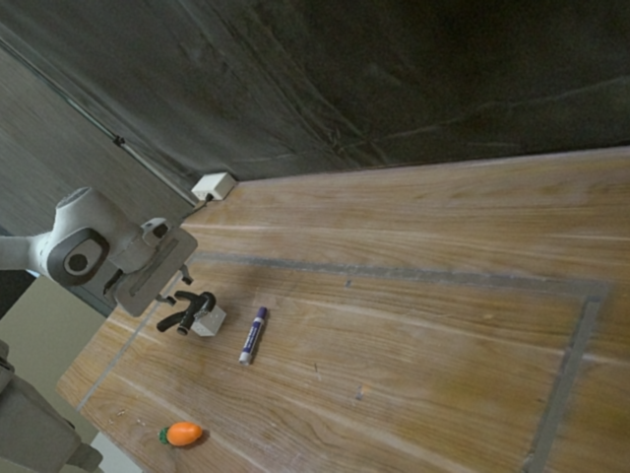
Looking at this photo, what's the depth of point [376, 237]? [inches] 39.8 inches
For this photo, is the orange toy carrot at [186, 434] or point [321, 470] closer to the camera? Point [321, 470]
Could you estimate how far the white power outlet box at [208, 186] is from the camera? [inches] 62.6 inches
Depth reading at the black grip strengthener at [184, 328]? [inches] 42.7 inches
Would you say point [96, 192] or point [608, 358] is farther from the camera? Point [96, 192]
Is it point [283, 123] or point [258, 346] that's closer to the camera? Point [258, 346]
